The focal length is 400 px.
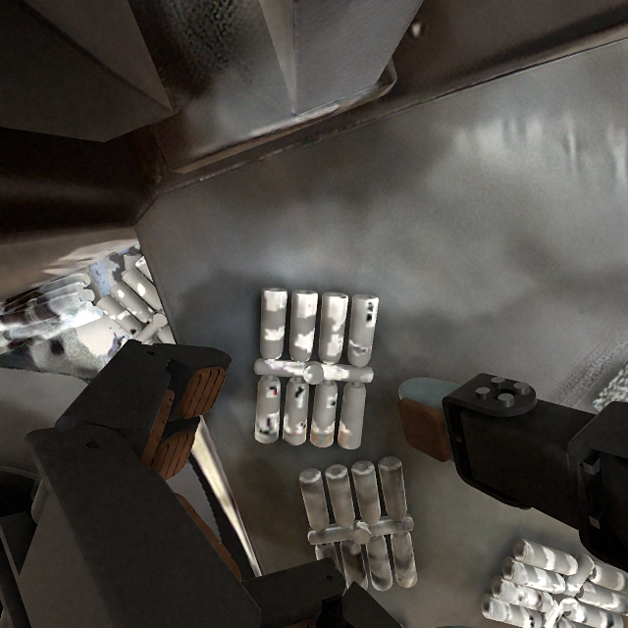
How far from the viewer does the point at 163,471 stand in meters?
0.131

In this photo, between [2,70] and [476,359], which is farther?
[476,359]

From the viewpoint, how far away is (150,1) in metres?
0.133

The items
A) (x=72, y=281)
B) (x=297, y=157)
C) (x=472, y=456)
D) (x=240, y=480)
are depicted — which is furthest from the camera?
(x=72, y=281)

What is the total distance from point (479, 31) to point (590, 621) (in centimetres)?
25.4

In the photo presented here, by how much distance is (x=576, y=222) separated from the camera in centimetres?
14.4

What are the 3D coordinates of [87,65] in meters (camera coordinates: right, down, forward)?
(-0.048, -0.053, 0.084)

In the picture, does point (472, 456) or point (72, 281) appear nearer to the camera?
point (472, 456)

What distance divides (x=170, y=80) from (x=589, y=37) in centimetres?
15.4

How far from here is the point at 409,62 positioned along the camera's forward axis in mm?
148

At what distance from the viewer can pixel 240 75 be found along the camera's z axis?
13.8 cm

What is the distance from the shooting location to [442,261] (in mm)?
147

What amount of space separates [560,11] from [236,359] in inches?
6.92

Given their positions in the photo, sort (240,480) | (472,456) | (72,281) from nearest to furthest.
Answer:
(472,456) < (240,480) < (72,281)

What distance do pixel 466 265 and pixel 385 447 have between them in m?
0.082

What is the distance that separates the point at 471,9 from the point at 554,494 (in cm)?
16.1

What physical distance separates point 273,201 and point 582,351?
133 mm

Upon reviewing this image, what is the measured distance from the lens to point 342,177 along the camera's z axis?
0.140 meters

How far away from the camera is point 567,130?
136 millimetres

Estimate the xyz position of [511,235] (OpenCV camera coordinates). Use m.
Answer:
(0.072, -0.029, 0.145)

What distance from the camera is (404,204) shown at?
0.466 ft

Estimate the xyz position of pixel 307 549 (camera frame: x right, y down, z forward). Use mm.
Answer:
(-3, 108, 182)

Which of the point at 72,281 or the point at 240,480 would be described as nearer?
the point at 240,480
